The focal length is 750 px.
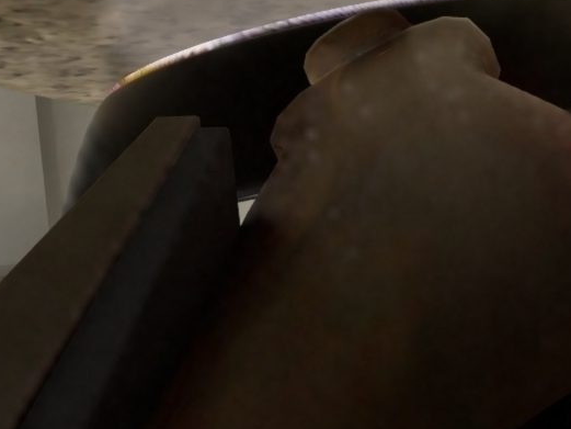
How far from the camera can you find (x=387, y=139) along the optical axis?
56 millimetres

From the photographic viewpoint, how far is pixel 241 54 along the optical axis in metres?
0.20

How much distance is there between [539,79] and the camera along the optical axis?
18.0 cm

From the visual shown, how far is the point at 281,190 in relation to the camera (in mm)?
68

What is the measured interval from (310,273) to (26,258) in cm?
2.0

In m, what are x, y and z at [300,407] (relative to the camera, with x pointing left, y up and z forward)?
(-0.001, -0.006, 0.025)

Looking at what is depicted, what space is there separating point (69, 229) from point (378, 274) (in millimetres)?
28

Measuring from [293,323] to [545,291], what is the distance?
0.56 inches

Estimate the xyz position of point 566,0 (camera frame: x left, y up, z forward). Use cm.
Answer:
(-8.1, 6.2, 20.4)

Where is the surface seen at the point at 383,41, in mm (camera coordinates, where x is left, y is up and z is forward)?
(-20, 36, 151)

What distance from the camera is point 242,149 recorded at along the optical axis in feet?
0.60

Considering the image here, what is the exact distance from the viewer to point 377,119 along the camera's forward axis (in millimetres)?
67

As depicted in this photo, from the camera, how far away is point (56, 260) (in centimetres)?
4.8

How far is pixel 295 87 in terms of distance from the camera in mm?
184

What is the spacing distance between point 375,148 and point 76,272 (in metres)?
0.02

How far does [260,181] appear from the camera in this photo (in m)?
0.18
